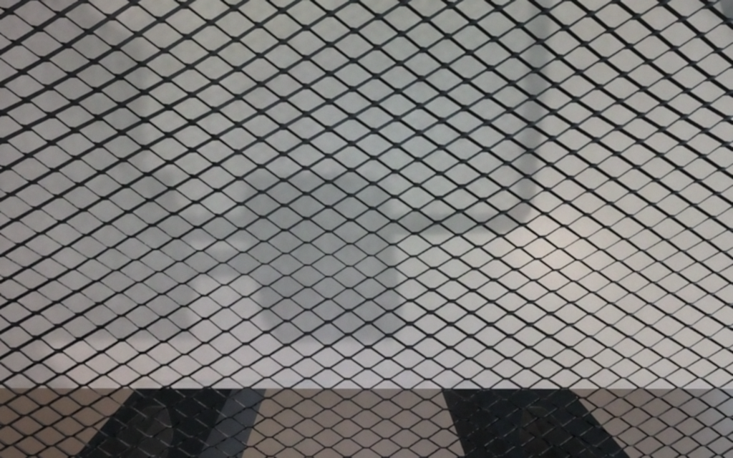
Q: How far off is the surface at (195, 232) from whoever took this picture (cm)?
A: Approximately 16.1 cm.
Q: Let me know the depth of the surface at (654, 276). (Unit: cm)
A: Approximately 17.0 cm.
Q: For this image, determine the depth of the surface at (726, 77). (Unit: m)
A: Approximately 0.156 m.
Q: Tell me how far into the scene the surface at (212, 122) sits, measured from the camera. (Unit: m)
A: Approximately 0.154 m.
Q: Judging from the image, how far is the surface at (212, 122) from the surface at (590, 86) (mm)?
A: Approximately 140 mm.
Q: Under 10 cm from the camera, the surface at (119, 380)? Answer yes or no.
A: No.
